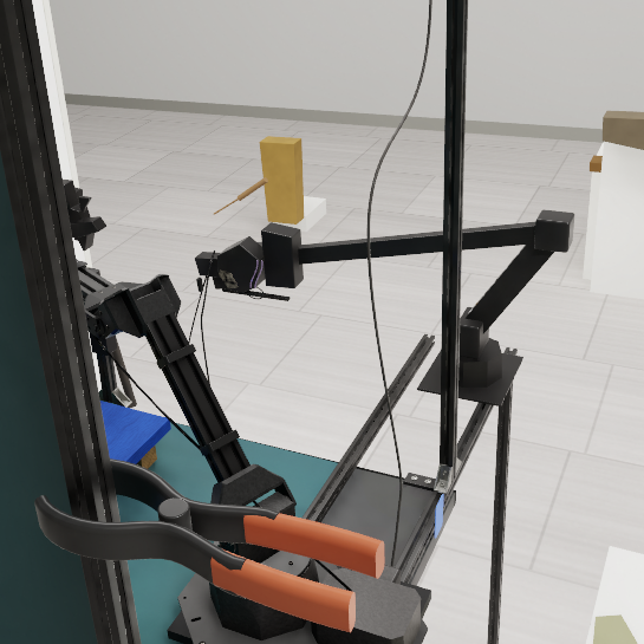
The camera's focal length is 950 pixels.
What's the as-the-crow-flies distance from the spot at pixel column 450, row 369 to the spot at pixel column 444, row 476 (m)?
0.18
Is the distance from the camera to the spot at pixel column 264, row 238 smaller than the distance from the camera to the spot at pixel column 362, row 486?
No
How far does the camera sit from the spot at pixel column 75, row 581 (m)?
0.62
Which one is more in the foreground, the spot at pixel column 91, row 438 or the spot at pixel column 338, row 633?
spot at pixel column 91, row 438
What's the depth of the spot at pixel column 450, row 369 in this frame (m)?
1.30
